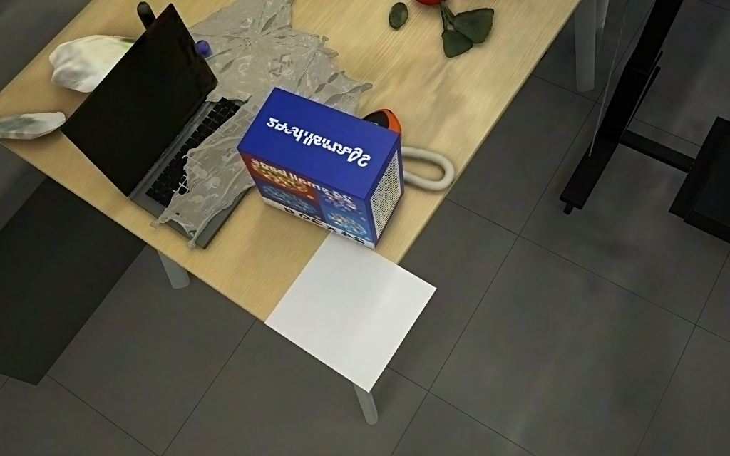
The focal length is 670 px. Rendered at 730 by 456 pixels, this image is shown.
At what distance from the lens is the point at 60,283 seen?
2088mm

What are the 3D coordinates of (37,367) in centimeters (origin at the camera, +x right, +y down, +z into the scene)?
(-106.5, 45.3, 218.2)

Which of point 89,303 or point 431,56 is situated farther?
point 89,303

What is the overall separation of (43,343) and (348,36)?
1.478 m

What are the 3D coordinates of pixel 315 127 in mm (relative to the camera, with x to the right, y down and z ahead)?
(-78, -158, 1052)

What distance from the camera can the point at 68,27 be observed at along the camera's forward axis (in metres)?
1.453

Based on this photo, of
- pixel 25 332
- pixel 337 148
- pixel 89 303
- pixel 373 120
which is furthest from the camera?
pixel 89 303

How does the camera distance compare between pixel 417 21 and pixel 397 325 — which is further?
pixel 417 21

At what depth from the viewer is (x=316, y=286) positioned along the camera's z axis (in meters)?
1.159

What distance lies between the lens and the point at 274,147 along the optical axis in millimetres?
1045

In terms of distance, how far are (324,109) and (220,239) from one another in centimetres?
32.3

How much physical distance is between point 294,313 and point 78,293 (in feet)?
4.350

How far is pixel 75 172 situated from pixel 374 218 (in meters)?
0.620

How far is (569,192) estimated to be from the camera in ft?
7.209

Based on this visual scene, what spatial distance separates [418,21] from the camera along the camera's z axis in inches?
53.94

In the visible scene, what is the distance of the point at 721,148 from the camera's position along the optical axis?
2128 mm

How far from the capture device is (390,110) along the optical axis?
4.095 feet
